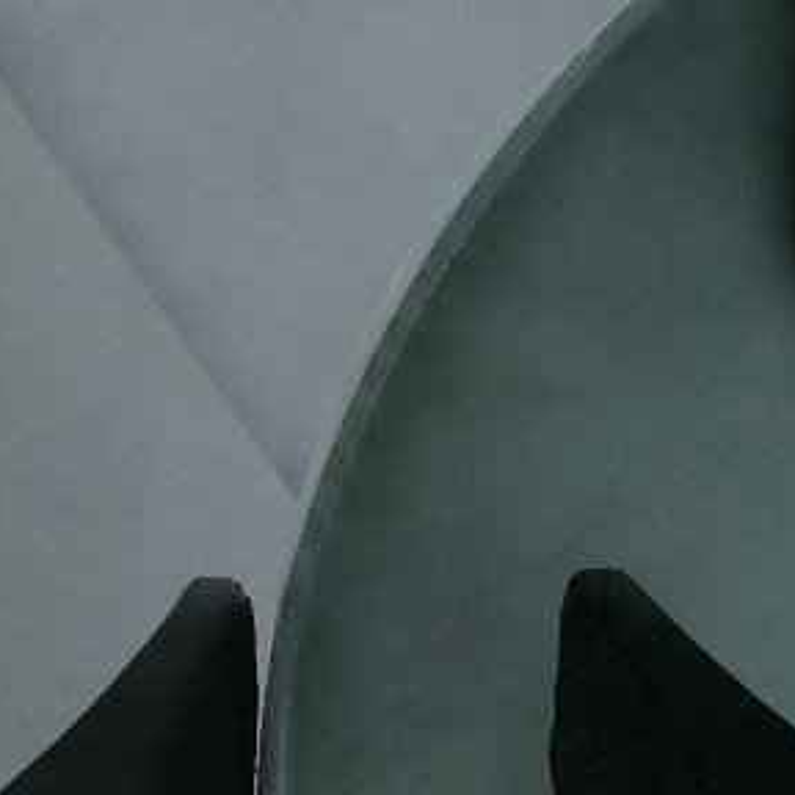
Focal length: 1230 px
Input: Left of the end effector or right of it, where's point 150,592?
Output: left
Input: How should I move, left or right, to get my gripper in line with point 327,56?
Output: left
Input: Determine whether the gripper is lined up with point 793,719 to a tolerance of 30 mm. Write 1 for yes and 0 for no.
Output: 0
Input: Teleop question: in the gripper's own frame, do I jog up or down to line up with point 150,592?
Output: down
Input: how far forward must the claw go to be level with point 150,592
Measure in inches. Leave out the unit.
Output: 9.8
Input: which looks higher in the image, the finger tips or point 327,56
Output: point 327,56
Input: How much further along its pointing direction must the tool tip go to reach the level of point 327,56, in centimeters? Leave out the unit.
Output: 41.8
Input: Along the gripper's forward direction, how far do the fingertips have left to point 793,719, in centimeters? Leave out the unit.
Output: 3.9
